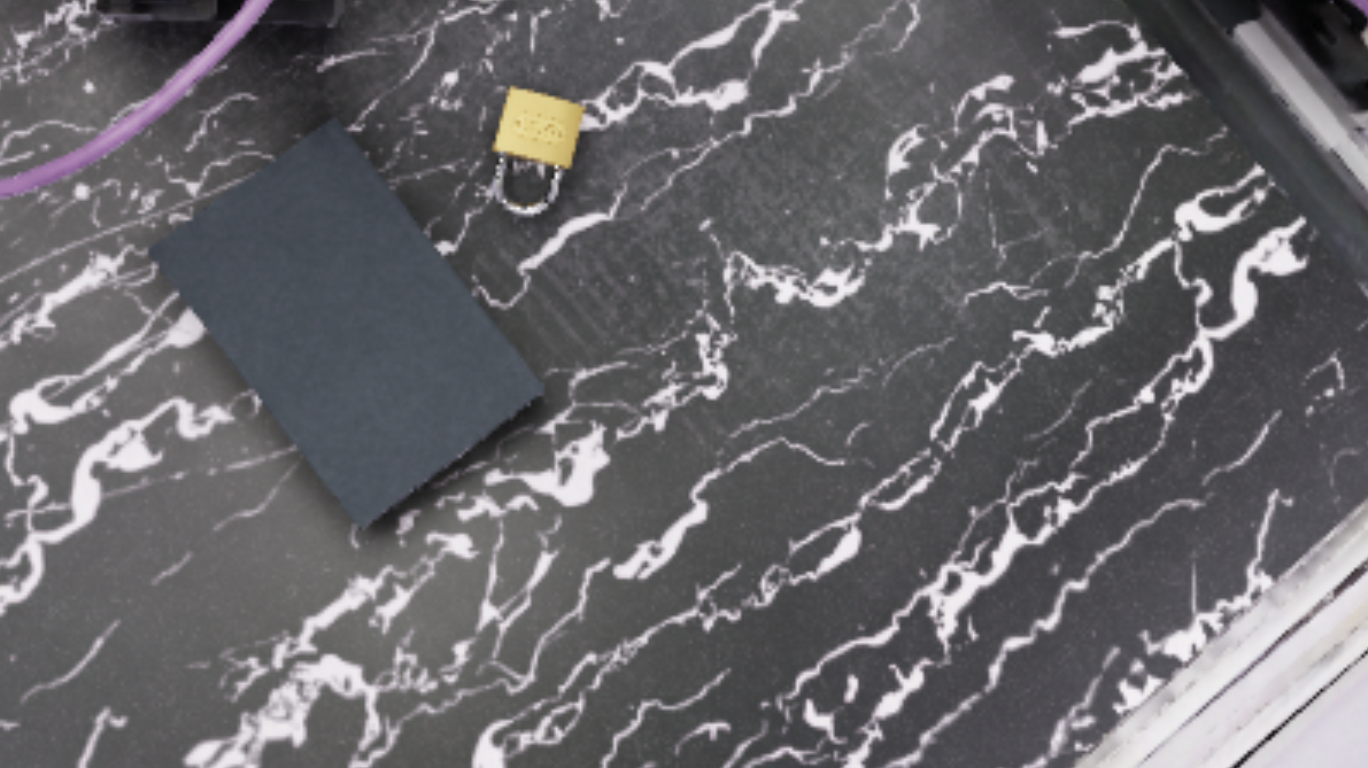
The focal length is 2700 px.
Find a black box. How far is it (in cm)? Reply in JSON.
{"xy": [256, 277], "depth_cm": 123.1}
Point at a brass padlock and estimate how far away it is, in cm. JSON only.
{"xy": [525, 129], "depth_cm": 127.2}
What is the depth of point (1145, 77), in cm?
134.2
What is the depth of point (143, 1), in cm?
118.0
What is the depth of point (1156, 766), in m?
1.323
